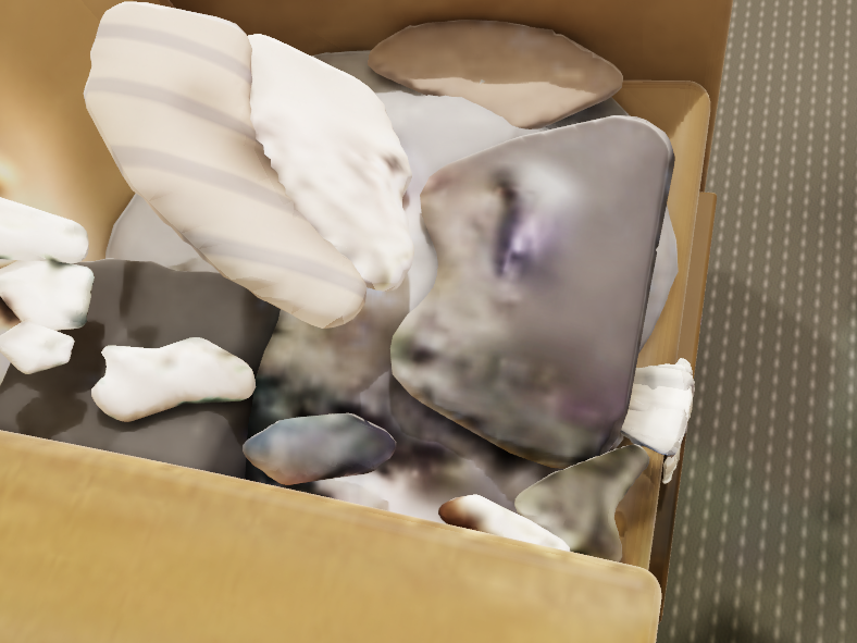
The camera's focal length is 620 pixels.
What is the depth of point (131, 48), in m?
0.394
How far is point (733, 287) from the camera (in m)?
0.995
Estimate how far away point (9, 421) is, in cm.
48.3
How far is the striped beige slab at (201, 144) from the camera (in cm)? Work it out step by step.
Real size ≈ 22.8 cm
Edge pixels: (133, 2), (280, 308)
Size in pixels = sqrt((280 - 133)^2 + (308 - 2)^2) = 339 px
Distance = focal length * real size / size in pixels = 620 * 22.8 / 339 = 41.7 cm
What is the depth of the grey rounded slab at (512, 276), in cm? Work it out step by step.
Real size ≈ 16.3 cm
Edge pixels: (438, 262), (648, 302)
Size in pixels = sqrt((648 - 438)^2 + (302 - 262)^2) = 214 px
Distance = focal length * real size / size in pixels = 620 * 16.3 / 214 = 47.2 cm
